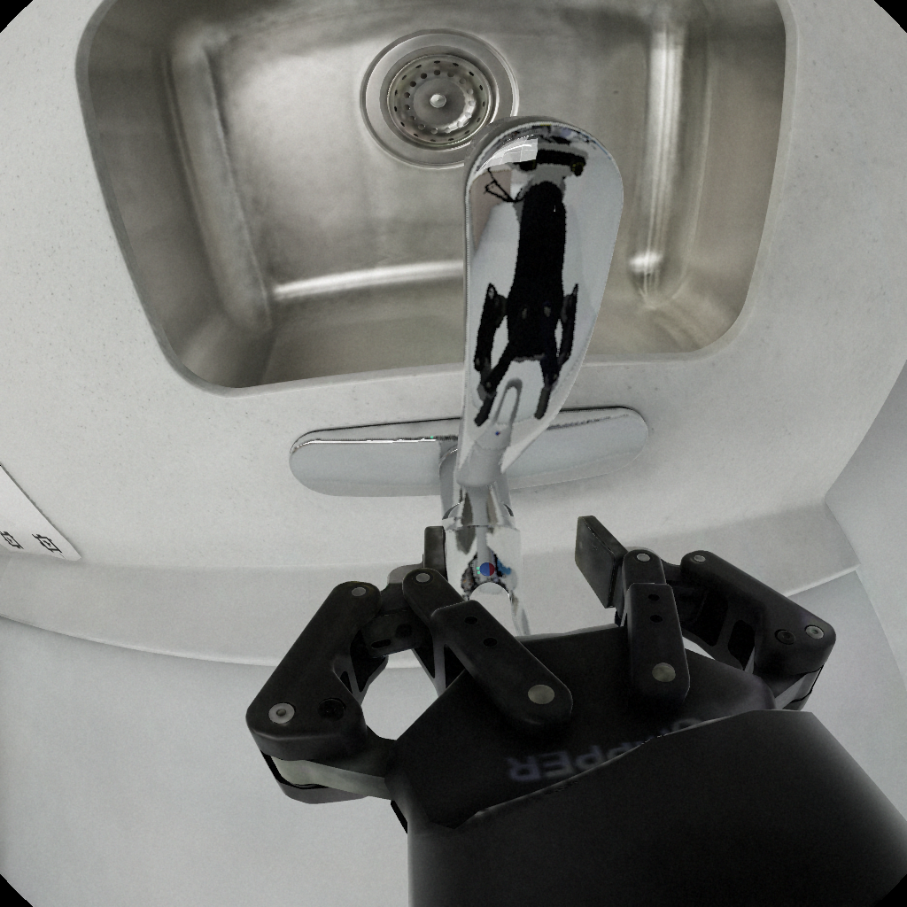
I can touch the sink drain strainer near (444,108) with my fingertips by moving 2cm to the left, 28cm up and 18cm forward.
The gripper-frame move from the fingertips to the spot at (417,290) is 4cm to the left, 12cm up and 22cm forward.
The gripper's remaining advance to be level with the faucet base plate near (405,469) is 11cm.
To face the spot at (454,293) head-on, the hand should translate 1cm to the left and 12cm up.
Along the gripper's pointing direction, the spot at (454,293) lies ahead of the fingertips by 21cm.
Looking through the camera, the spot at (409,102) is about 27cm away.
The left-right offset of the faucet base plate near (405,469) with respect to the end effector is 5cm to the left.
